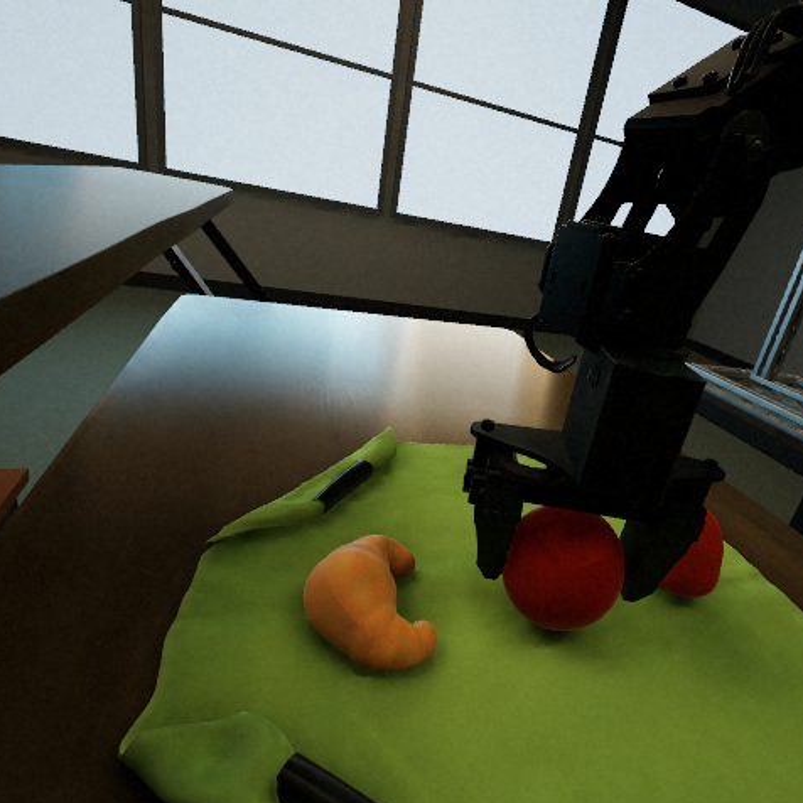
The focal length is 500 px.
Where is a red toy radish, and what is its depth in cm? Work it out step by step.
Pixel: (571, 589)
Opposite edges: (506, 560), (623, 580)
Size in the image = √((623 − 506)² + (580 − 560)²) = 119 px
Physical size ≈ 4.8 cm
Distance = focal length × physical size ÷ size in the image = 500 × 4.8 ÷ 119 = 20.2 cm
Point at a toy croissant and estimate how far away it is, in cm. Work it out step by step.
Pixel: (363, 589)
Opposite edges: (348, 543), (384, 671)
Size in the image = √((384 − 348)² + (671 − 543)²) = 133 px
Physical size ≈ 5.0 cm
Distance = focal length × physical size ÷ size in the image = 500 × 5.0 ÷ 133 = 18.8 cm
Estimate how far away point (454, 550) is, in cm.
25.3
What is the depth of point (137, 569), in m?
0.206
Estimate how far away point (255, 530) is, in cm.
23.6
